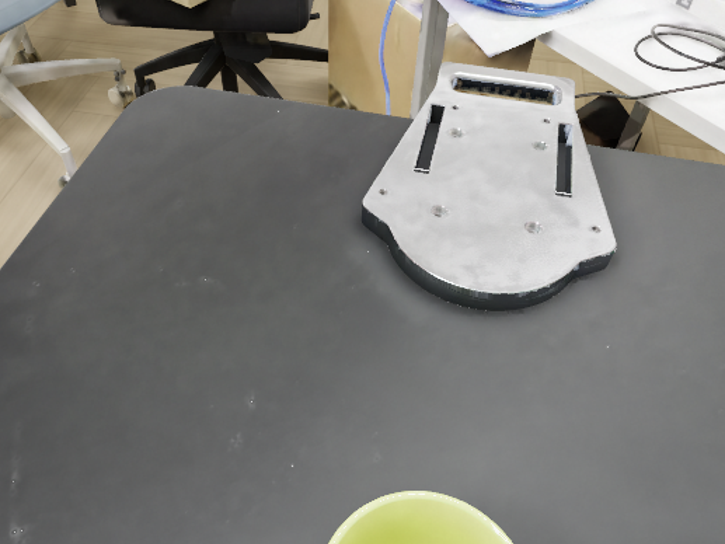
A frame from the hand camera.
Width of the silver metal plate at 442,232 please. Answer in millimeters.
200
